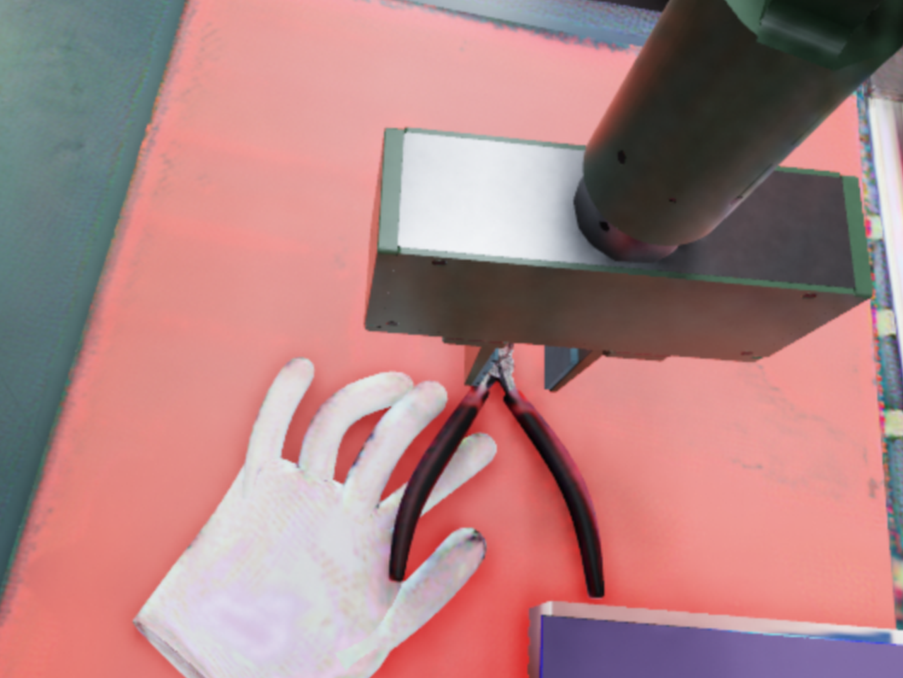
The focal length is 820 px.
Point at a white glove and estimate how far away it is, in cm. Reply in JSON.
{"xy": [253, 596], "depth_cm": 37.3}
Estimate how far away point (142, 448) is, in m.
0.400
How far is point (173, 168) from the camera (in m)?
0.457
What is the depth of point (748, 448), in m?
0.435
